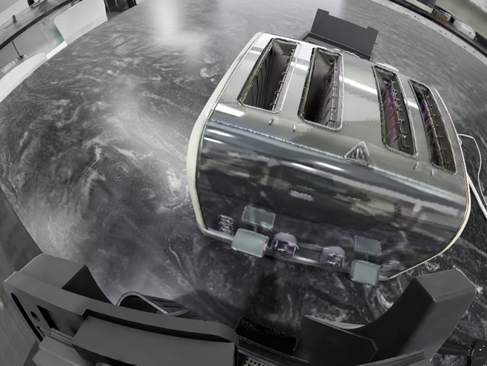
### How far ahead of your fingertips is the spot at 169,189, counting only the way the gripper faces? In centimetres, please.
20.8 centimetres

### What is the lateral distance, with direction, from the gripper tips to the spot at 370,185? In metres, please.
Right by 0.090 metres

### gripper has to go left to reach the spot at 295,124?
No

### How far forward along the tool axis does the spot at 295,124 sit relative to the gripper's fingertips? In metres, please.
0.072 metres

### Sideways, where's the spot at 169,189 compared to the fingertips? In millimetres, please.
Left by 118 millimetres

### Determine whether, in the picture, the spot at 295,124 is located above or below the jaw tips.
Above

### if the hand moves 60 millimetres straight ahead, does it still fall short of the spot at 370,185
No

